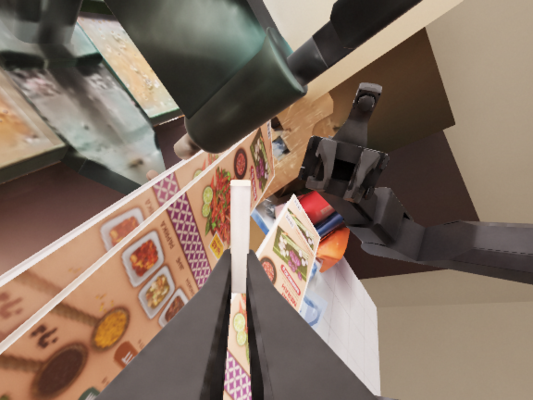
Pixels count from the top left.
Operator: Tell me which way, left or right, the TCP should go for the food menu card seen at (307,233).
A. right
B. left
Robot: A.
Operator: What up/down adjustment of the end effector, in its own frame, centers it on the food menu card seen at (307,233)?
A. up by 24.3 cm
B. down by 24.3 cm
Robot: B.
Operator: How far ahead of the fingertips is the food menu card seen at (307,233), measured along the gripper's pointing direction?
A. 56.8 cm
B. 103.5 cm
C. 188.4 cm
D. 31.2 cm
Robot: D.
